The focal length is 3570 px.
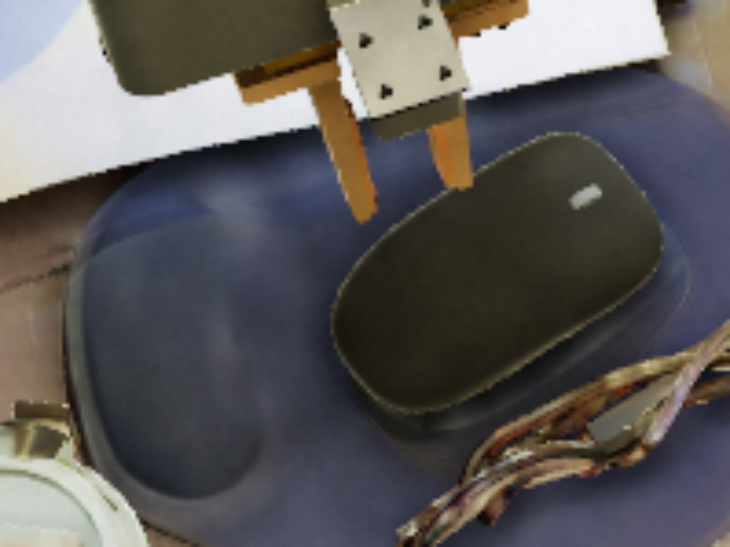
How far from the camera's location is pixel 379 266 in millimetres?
1102

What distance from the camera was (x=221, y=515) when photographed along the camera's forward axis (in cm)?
110.3

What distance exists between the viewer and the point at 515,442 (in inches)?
43.64

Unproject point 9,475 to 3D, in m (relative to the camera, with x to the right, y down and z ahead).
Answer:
(-0.086, 0.049, 0.866)

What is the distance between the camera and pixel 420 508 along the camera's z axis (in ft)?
3.614

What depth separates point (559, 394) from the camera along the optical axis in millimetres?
1114

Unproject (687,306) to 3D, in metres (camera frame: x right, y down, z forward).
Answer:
(0.102, 0.010, 1.124)

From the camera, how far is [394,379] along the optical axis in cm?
109.6

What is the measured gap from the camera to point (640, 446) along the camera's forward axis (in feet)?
3.559

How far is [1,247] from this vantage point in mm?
1145
